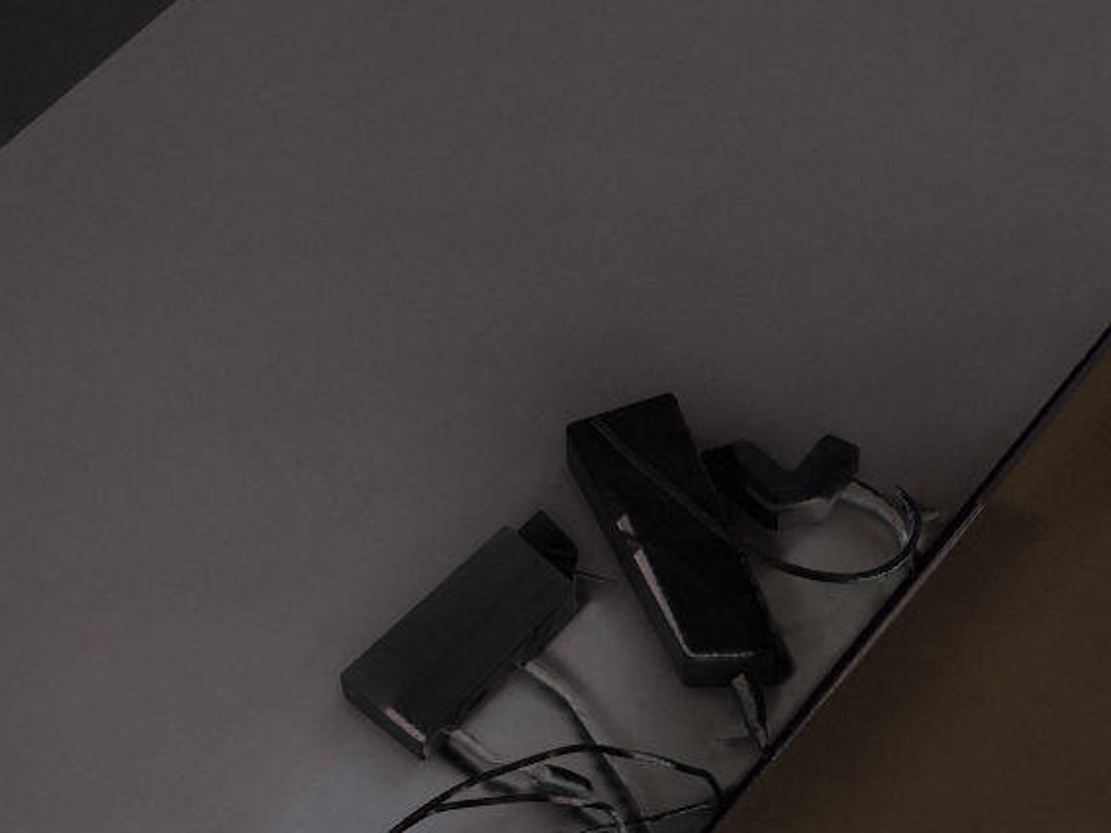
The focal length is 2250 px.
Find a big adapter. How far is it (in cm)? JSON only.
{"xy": [718, 596], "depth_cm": 139.2}
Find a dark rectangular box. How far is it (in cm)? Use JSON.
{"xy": [524, 596], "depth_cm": 141.6}
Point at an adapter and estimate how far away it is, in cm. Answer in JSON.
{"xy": [798, 490], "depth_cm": 144.9}
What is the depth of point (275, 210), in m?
1.65
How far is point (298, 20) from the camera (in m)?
1.76
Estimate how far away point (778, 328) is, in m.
1.56
